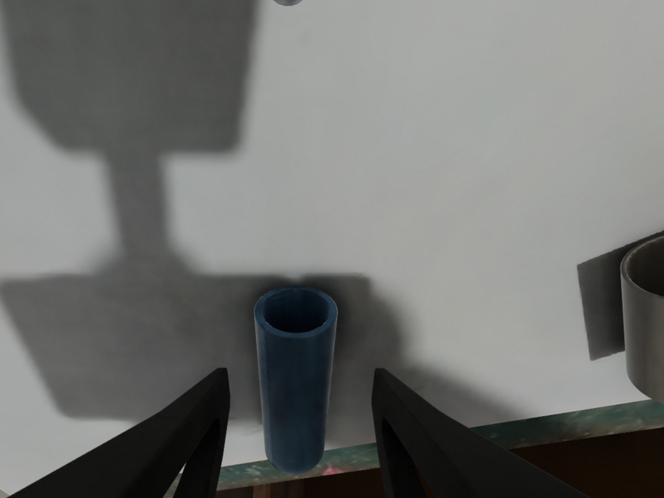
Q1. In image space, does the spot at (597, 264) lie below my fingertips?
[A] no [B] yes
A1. A

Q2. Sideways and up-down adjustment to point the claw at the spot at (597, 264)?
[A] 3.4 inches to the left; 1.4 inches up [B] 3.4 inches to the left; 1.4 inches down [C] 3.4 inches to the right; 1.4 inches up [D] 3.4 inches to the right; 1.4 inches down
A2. C

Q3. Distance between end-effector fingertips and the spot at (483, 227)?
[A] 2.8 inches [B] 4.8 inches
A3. A

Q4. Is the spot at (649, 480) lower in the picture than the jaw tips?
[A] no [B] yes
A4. B

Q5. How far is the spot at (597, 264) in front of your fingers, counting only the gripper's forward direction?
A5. 0.3 inches

